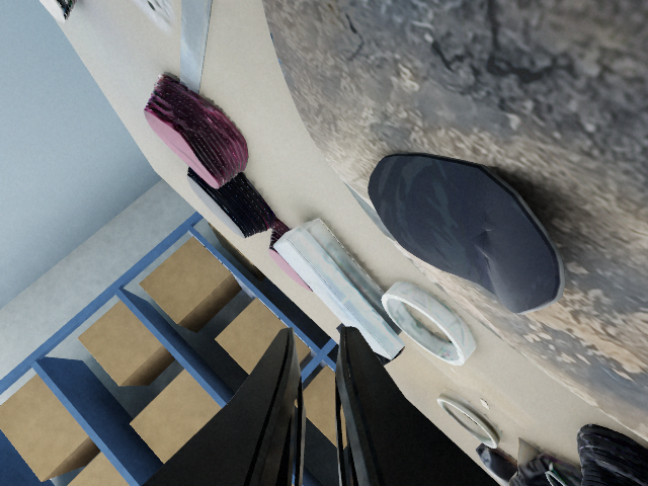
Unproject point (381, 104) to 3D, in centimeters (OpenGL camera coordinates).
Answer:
(2.6, 6.2, -17.7)

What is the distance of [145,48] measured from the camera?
0.399m

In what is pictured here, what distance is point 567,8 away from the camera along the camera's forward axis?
0.098m

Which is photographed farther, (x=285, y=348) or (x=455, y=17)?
(x=455, y=17)

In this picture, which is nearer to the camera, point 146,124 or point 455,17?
point 455,17

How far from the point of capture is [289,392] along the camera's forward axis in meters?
0.075

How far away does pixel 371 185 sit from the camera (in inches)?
8.70

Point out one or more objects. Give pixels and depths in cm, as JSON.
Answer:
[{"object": "white tape ring", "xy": [421, 297], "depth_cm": 32.9}, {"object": "dark insole", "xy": [448, 195], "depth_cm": 18.3}, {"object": "steel ruler", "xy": [196, 24], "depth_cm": 27.7}]

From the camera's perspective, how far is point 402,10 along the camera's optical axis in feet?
0.437

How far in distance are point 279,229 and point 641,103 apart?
0.424 meters

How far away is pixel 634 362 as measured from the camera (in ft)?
0.590

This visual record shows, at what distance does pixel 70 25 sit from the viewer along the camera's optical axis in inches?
22.27

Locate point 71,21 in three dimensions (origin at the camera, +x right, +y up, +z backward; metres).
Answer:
(-0.349, 0.306, -0.544)

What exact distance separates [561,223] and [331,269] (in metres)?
0.250

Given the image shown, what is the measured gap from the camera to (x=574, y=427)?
31.6 centimetres

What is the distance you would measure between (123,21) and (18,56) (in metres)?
1.585

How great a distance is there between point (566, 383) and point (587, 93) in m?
0.197

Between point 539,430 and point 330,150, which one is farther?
point 539,430
